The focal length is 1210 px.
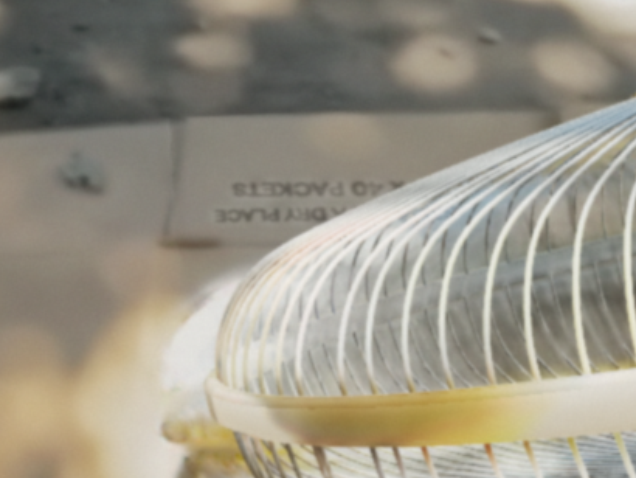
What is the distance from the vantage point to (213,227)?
0.823 m

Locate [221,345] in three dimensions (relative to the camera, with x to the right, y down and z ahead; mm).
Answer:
(-37, 41, 472)

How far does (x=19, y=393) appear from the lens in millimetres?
731

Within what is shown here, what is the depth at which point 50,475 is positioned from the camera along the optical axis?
683 mm

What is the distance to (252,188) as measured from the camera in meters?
0.847

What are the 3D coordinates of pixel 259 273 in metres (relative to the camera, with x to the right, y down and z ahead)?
(-0.022, 0.013, 0.462)

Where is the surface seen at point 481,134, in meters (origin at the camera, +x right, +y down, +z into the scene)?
(0.118, -0.075, 0.872)

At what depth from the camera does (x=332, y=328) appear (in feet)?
2.157

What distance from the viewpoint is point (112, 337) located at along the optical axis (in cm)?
75.9

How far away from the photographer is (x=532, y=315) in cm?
74.9

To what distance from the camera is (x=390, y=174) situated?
0.847 m

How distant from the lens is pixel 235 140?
884 millimetres
